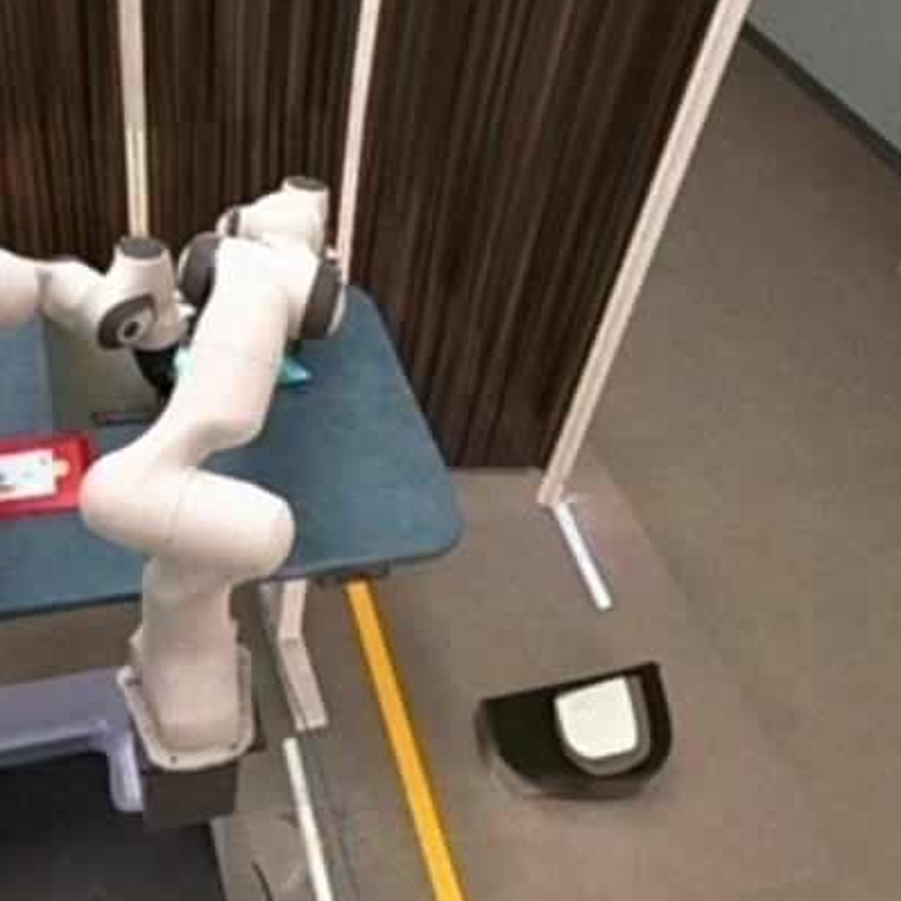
Q1. Distance from camera: which is greater, the white picture card at pixel 30,469 or the black d-shaped block at pixel 526,748?
A1. the black d-shaped block

Q2. How far is it from the white rounded slab at pixel 596,734 over to the white picture card at pixel 30,469?
A2. about 1.24 meters

Q3. Give the true size of the black d-shaped block at pixel 526,748 along its longest axis.
A3. about 0.42 meters

Q4. Find the true width of the black d-shaped block at pixel 526,748.
A4. about 0.26 meters

Q5. Depth reading at the white rounded slab at pixel 596,734?
A5. about 2.17 meters

